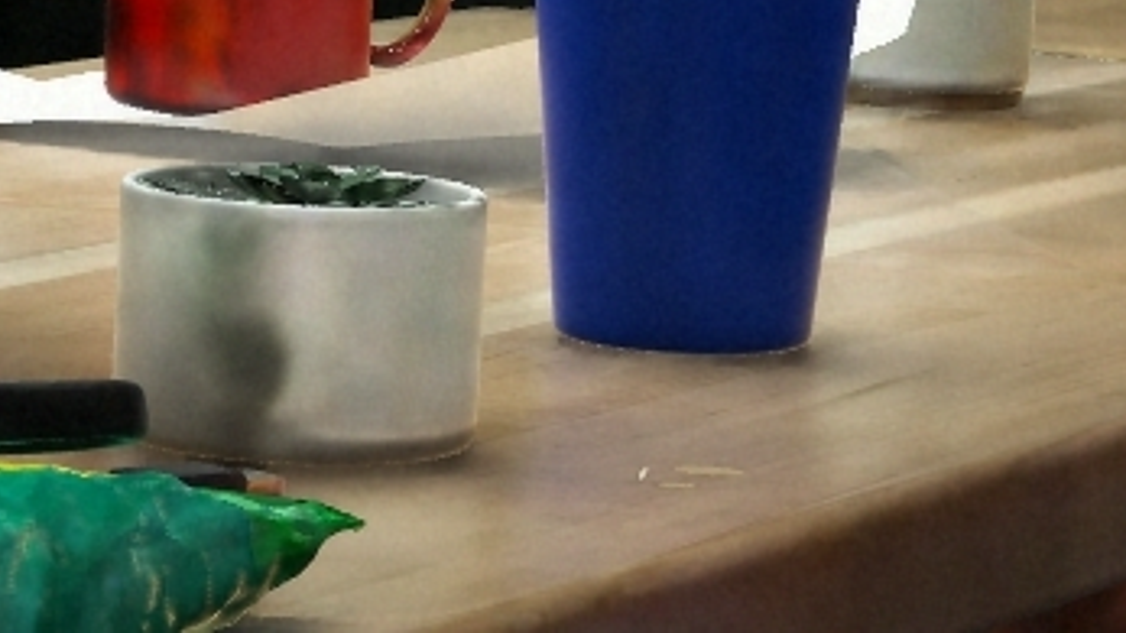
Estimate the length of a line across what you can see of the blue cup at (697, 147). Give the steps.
Physical size ~ 7.2 cm
Edge pixels: (541, 147), (837, 147)
Apparent size = 837 - 541 = 296 px
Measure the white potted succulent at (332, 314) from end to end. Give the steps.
Physical size ~ 8.0 cm
Edge pixels: (113, 305), (483, 321)
Apparent size = sqrt((483 - 113)**2 + (321 - 305)**2) = 370 px
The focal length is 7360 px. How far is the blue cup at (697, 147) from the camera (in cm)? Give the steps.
Distance from the camera = focal length * physical size / apparent size = 7360 * 7.2 / 296 = 179.0 cm
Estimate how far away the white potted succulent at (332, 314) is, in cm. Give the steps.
Distance from the camera = focal length * physical size / apparent size = 7360 * 8.0 / 370 = 159.1 cm
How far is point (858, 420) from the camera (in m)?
1.689
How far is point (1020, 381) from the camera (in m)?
1.769
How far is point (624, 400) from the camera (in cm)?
170.4
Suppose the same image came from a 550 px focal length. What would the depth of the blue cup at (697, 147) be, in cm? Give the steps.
Distance from the camera = focal length * physical size / apparent size = 550 * 7.2 / 296 = 13.4 cm
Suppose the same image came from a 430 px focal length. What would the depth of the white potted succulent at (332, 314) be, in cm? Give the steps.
Distance from the camera = focal length * physical size / apparent size = 430 * 8.0 / 370 = 9.3 cm
